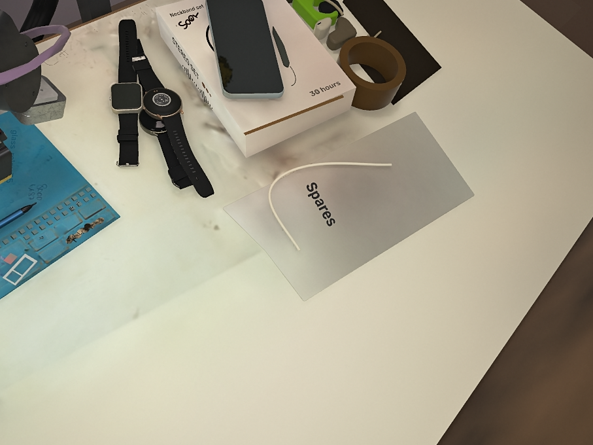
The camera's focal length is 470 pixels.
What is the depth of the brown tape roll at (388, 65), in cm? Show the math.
Actual size ≈ 10.8 cm
Edge pixels: (361, 36), (385, 106)
Apparent size = √((385 − 361)² + (106 − 36)²) = 74 px
Depth = focal length × actual size ÷ apparent size = 470 × 10.8 ÷ 74 = 68.6 cm
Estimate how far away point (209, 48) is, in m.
0.59
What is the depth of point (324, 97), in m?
0.61
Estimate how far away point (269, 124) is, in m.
0.57
